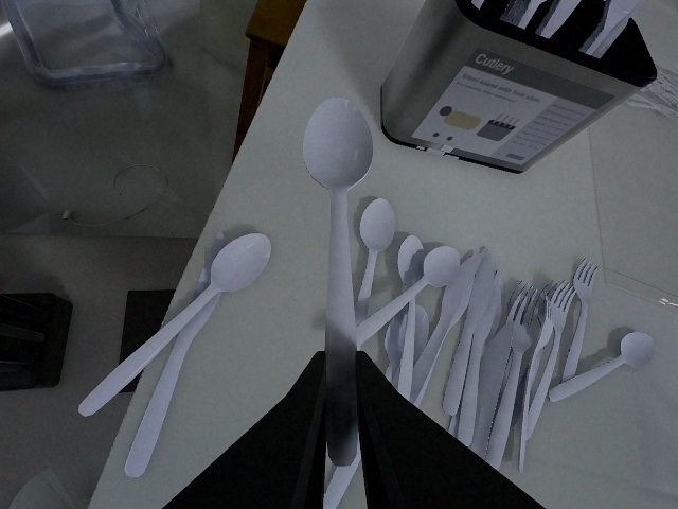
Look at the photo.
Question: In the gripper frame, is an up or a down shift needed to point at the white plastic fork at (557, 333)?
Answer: Down.

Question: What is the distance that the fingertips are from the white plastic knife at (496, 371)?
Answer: 20.2 cm.

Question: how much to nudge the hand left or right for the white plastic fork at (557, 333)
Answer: 19.4 cm right.

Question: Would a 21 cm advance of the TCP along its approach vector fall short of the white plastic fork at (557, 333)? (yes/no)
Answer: No.

